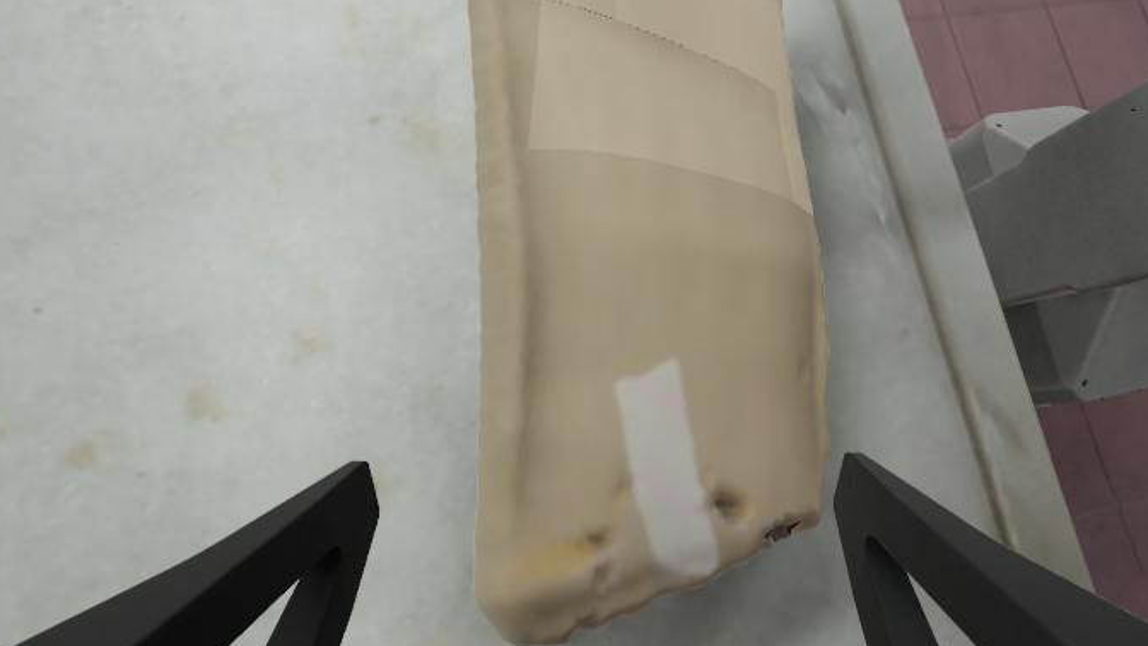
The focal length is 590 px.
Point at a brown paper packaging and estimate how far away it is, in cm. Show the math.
Position in the image: (725, 446)
Opposite edges: (648, 32), (651, 601)
Size in pixels = √((651 − 648)² + (601 − 32)²) = 569 px
Physical size ≈ 16.4 cm
Depth = focal length × physical size / size in pixels = 590 × 16.4 / 569 = 17.0 cm
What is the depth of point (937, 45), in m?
1.439
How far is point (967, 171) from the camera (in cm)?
101.1
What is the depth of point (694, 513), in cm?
16.1
